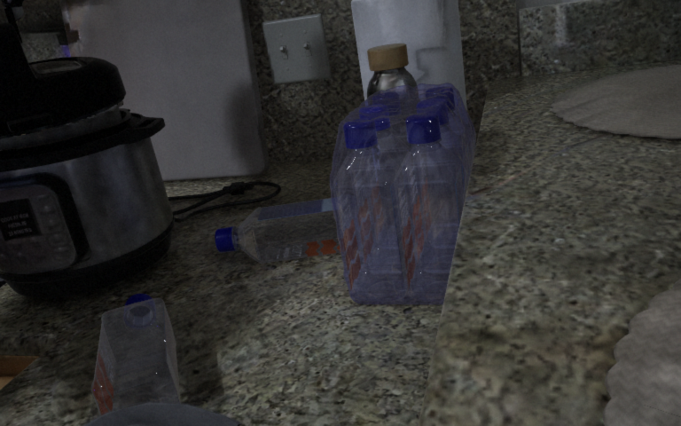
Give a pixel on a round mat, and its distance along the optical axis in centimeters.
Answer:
(649, 112), 69.1 centimeters

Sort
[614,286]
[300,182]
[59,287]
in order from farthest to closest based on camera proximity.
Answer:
[300,182] → [59,287] → [614,286]

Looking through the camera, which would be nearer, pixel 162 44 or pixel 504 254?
pixel 504 254

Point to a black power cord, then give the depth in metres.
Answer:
(235,188), 1.028 metres

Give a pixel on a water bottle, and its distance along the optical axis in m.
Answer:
[280,231], 0.742 m

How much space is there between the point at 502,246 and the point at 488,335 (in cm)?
11.6

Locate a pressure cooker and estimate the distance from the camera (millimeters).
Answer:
(84, 185), 703 millimeters

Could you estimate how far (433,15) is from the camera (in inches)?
31.67

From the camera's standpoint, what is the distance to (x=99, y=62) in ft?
2.297

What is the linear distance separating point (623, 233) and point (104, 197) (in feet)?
1.846

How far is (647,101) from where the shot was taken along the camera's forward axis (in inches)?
28.92

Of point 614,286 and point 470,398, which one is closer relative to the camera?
point 470,398

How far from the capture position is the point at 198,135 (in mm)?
1143

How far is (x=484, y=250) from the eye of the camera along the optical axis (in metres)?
0.443

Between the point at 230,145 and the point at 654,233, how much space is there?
2.729 ft

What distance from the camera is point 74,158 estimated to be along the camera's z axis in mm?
690

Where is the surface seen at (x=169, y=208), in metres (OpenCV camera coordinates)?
(-0.237, -0.007, 0.841)

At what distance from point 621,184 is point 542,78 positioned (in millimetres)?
514

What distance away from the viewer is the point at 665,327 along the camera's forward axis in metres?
0.318

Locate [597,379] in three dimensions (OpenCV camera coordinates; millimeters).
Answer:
(125, 81, 295)

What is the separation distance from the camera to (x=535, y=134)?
0.698 metres
